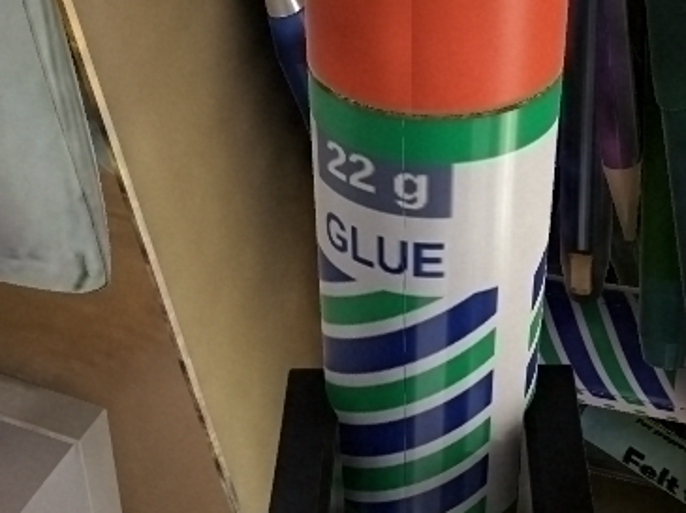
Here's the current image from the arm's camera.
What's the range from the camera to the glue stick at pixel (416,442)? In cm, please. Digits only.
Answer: 13.5
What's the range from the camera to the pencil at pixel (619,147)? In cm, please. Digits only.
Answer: 20.6
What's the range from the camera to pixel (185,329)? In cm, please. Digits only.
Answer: 21.0
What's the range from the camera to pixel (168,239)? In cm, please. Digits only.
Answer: 20.2
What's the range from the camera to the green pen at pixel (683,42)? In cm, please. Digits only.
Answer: 18.4
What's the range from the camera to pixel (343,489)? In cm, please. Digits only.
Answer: 14.7
